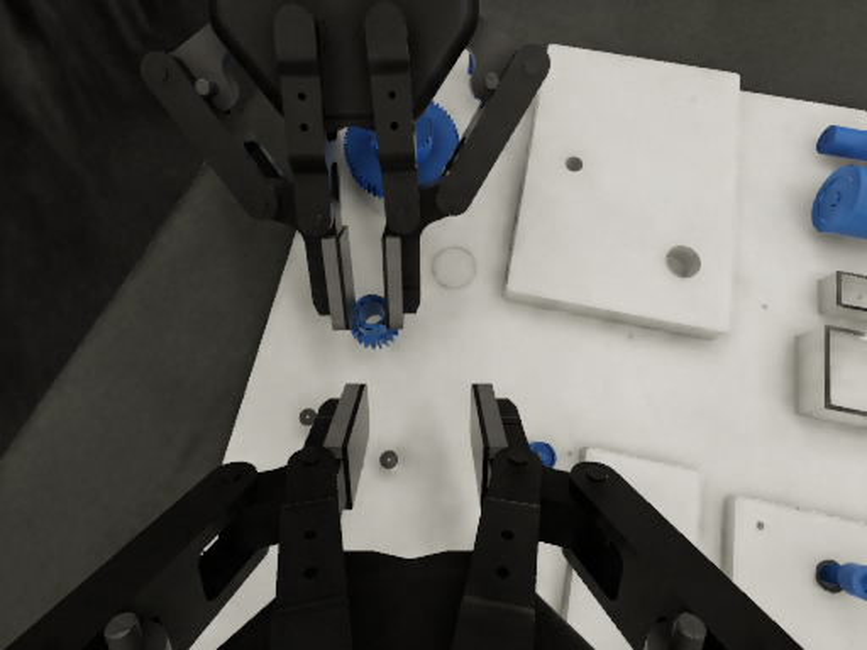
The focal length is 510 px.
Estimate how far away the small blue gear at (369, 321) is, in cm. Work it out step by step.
Real size ≈ 2.4 cm
Edges: (360, 298), (381, 348)
Size in the image = √((381 − 360)² + (348 − 298)²) = 54 px
Distance = focal length × real size ÷ size in the image = 510 × 2.4 ÷ 54 = 22.7 cm
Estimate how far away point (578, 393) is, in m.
0.24
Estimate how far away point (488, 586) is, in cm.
8.9
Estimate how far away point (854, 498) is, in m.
0.23
